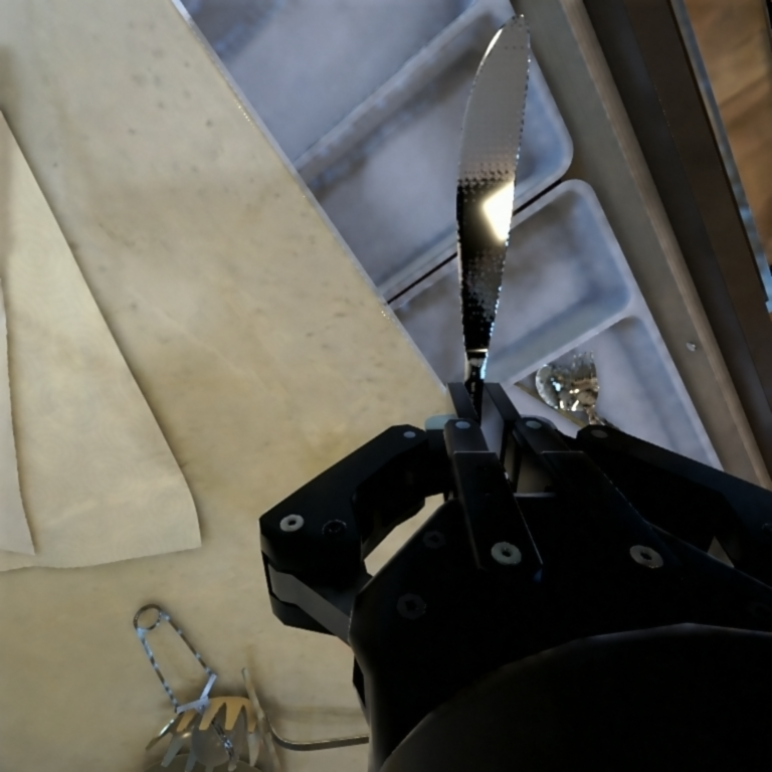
[request] In order to align with the silver spoon, should the arm translate left or right? Format: JSON
[reply] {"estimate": "right"}
[request] Which way should the end effector shift to line up with the off-white sheets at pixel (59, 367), left or right? Format: JSON
[reply] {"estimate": "left"}
[request] Would you need to slide right to line up with the spaghetti server at pixel (231, 706)? Format: JSON
[reply] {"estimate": false}
